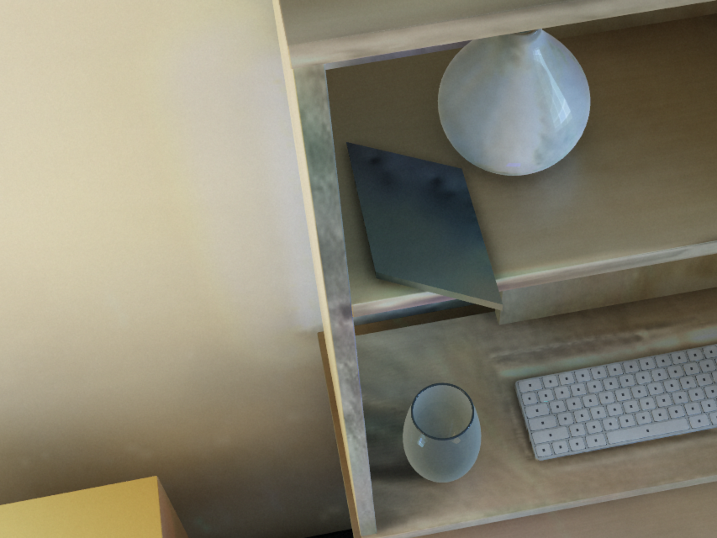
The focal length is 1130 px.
i need the depth for the notebook at pixel (403,192)
A: 59 cm
B: 28 cm
C: 41 cm
D: 86 cm
=> D
Tell me the distance from the camera to the white keyboard at pixel (652,390).
A: 127 cm
B: 316 cm
C: 200 cm
=> A
How far from the camera would you say the white vase at pixel (522,107) is?
A: 339 cm
B: 39 cm
C: 80 cm
D: 165 cm
=> C
